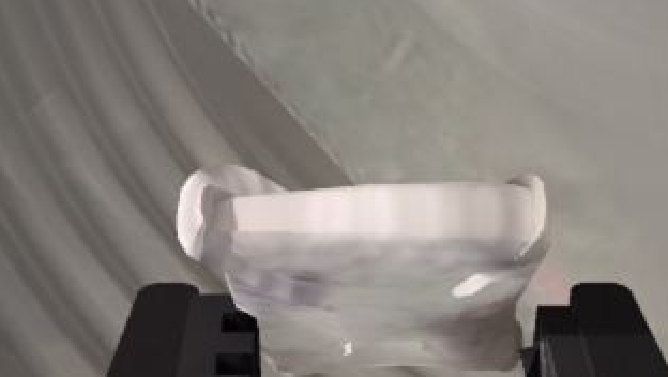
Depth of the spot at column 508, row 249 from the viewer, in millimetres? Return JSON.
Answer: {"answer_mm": 62}
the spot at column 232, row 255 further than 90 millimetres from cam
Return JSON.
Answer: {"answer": false}
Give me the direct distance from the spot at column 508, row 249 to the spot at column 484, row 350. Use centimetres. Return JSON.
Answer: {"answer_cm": 1.9}
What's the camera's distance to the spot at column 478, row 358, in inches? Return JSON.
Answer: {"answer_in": 3.2}
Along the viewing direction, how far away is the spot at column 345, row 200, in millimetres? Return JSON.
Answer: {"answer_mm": 62}
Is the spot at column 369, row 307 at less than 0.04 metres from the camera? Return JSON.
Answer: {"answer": false}
